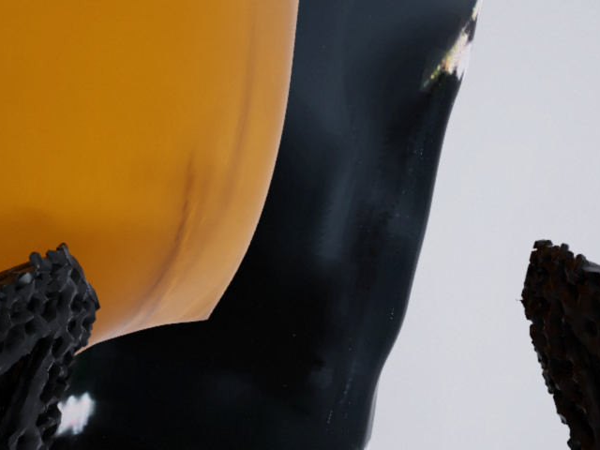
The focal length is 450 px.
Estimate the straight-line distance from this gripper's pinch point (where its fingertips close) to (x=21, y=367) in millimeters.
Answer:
54

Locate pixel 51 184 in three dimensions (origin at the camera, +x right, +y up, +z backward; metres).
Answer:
(-0.065, 0.011, -0.119)

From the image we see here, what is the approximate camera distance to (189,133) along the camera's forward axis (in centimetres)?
17.2

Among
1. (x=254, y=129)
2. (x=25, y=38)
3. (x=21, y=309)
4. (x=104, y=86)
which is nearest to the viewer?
(x=21, y=309)

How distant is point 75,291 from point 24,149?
44 mm

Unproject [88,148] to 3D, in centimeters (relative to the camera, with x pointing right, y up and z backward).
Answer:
(-5.9, 2.1, -12.6)

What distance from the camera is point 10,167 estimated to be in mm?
108

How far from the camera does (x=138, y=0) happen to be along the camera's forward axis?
0.13 meters

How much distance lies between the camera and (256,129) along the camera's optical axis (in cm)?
24.9

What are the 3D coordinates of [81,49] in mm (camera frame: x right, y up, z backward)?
(-56, 45, -116)

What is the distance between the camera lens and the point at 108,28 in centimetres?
12.2

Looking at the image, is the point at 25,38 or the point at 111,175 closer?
the point at 25,38

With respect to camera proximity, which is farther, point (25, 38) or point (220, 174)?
point (220, 174)

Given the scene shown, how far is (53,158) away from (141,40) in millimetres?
44

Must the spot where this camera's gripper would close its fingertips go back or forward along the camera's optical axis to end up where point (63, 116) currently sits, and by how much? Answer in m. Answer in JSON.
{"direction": "forward", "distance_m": 0.024}

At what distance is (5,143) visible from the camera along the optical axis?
0.11 meters

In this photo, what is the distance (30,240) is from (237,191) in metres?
0.14

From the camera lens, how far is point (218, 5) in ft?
0.55

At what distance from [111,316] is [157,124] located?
81 mm

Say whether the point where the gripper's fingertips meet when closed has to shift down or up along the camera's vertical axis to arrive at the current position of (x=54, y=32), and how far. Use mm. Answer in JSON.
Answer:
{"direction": "up", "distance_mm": 57}

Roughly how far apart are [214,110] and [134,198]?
0.06 m

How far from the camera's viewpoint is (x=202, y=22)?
0.526ft

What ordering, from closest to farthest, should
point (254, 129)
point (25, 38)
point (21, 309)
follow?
point (21, 309) → point (25, 38) → point (254, 129)

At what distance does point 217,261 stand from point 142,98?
0.16 metres

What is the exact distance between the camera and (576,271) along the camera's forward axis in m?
0.07

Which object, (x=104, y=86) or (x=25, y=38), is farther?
(x=104, y=86)

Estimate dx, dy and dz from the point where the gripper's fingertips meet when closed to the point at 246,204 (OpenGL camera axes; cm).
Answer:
(-3.5, 2.3, -18.7)
